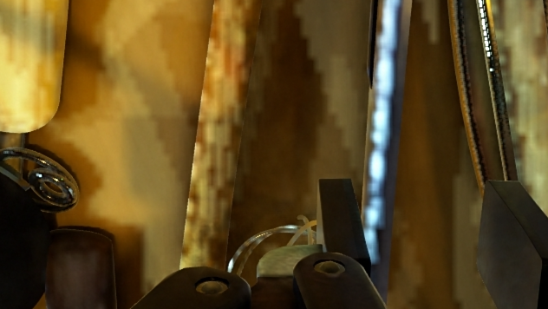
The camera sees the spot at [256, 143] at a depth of 24.0 centimetres.
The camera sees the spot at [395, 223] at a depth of 24.7 centimetres.
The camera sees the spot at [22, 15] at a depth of 21.7 centimetres.
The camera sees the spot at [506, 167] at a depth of 21.7 centimetres.
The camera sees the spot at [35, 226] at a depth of 24.2 centimetres.
